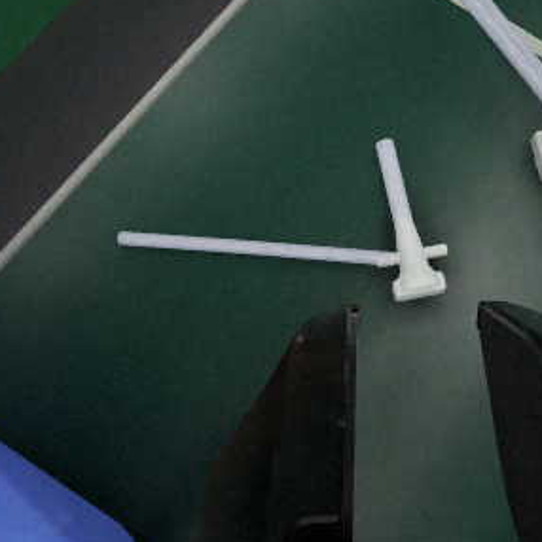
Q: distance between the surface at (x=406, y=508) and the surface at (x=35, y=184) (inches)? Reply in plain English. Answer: Estimated: 5.2 inches.
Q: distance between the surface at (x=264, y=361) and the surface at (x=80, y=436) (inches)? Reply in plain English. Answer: Estimated: 1.9 inches.
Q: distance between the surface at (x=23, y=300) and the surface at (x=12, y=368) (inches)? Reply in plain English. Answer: Estimated: 0.7 inches.
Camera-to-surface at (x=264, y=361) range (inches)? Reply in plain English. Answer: I'd estimate 6.1 inches.
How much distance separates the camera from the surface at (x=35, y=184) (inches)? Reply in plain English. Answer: 6.8 inches from the camera.
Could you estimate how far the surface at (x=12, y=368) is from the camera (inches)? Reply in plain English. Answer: Roughly 6.4 inches from the viewpoint.
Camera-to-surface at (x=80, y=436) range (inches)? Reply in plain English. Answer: Roughly 6.2 inches from the viewpoint.
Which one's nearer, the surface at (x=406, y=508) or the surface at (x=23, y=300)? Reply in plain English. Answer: The surface at (x=406, y=508) is closer.
